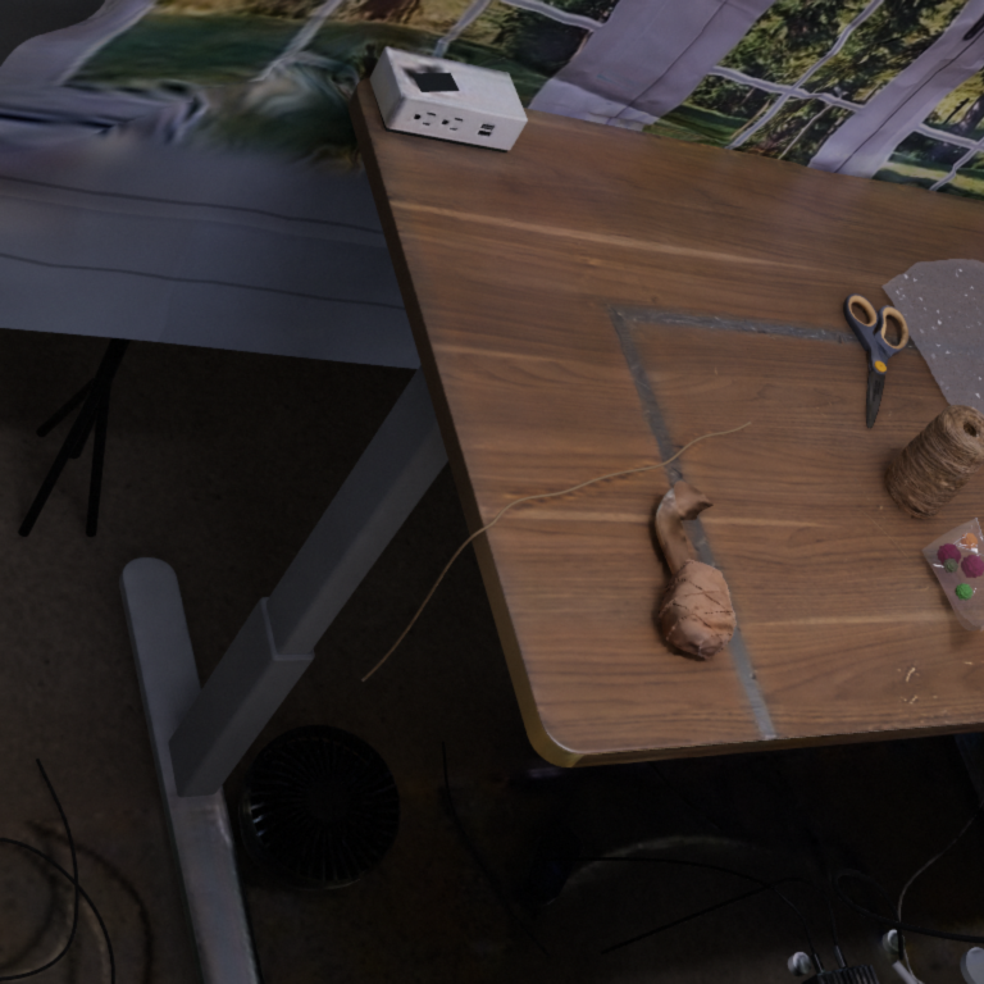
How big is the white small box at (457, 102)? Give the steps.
Physical size ≈ 15.3 cm
Endpoints: (371, 85), (526, 116)
Apparent size = √((526 - 371)² + (116 - 85)²) = 158 px
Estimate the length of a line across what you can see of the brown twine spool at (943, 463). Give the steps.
Physical size ≈ 7.0 cm
Endpoints: (916, 435), (965, 485)
Apparent size = √((965 - 916)² + (485 - 435)²) = 70 px
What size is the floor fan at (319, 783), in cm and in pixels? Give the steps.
Physical size ≈ 21.1 cm
Endpoints: (319, 725), (319, 890)
Apparent size = 890 - 725 = 165 px
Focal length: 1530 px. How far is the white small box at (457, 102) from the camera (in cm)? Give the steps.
Distance from the camera = focal length · physical size / apparent size = 1530 · 15.3 / 158 = 148.2 cm
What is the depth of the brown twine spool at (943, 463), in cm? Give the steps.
Distance from the camera = focal length · physical size / apparent size = 1530 · 7.0 / 70 = 153.0 cm
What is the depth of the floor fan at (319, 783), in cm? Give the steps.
Distance from the camera = focal length · physical size / apparent size = 1530 · 21.1 / 165 = 195.7 cm
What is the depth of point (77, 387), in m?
2.189
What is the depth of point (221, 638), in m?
2.076
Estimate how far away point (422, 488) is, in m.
1.453
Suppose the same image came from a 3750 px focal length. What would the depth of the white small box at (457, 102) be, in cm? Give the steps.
Distance from the camera = focal length · physical size / apparent size = 3750 · 15.3 / 158 = 363.1 cm
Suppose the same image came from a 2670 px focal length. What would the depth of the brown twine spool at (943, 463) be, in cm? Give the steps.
Distance from the camera = focal length · physical size / apparent size = 2670 · 7.0 / 70 = 267.0 cm
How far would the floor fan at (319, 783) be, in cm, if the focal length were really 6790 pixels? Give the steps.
Distance from the camera = focal length · physical size / apparent size = 6790 · 21.1 / 165 = 868.3 cm
